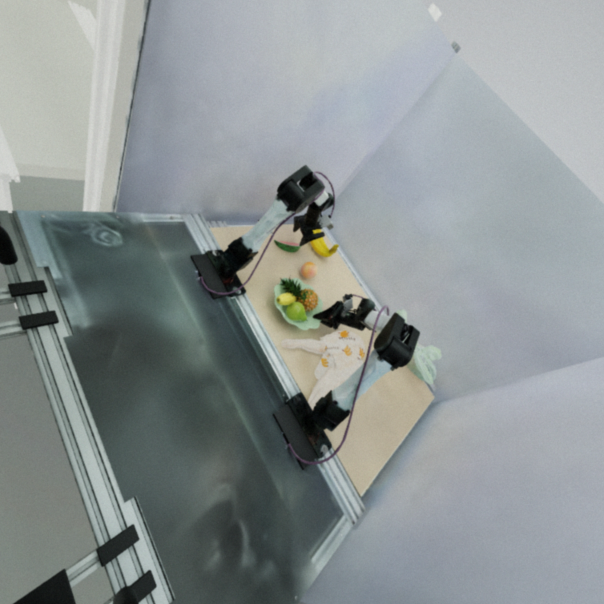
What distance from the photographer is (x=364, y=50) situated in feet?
3.02

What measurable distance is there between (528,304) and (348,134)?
1008 millimetres

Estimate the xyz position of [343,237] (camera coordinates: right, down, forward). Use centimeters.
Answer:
(24.0, -37.0, 167.0)

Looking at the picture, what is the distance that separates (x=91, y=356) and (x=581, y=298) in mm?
1562

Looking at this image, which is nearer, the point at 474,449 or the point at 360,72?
the point at 474,449

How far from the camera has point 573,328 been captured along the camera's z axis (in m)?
1.07

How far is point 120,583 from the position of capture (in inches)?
21.66

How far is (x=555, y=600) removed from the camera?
42.2 cm

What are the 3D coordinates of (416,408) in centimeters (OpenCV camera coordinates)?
(52.4, 48.5, 130.8)

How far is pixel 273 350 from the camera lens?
1.04 meters

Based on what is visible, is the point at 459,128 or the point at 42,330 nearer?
the point at 42,330

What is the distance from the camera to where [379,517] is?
32.74 inches

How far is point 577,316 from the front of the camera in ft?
3.45

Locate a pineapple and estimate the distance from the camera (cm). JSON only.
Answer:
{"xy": [309, 295], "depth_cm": 114.3}

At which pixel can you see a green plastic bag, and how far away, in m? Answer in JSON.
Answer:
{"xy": [425, 368], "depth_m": 1.305}

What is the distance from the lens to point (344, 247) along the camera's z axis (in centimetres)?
167.7

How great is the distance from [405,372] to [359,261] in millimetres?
643

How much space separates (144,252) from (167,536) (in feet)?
2.51

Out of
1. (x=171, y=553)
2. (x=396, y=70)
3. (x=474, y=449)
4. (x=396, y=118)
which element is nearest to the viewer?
(x=171, y=553)
